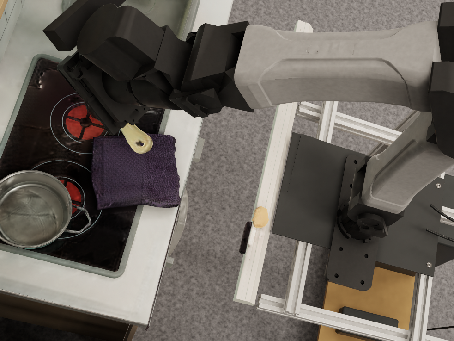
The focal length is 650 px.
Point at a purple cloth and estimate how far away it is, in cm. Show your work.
Position in the image: (132, 187)
Endpoints: (91, 174), (177, 169)
Apparent size = sqrt((177 - 91)^2 + (174 - 169)^2) = 86 px
True size ≈ 11.3 cm
Distance from the camera = focal length * true size / apparent size = 650 * 11.3 / 86 = 85.4 cm
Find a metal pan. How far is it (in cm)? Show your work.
Position in the image: (34, 226)
Endpoints: (45, 172), (45, 245)
Apparent size = 245 - 172 = 73 px
True size ≈ 9.4 cm
Distance from the camera = focal length * true size / apparent size = 650 * 9.4 / 73 = 83.7 cm
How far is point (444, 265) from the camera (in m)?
1.726
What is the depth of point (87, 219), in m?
0.850
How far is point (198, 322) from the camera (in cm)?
149.7
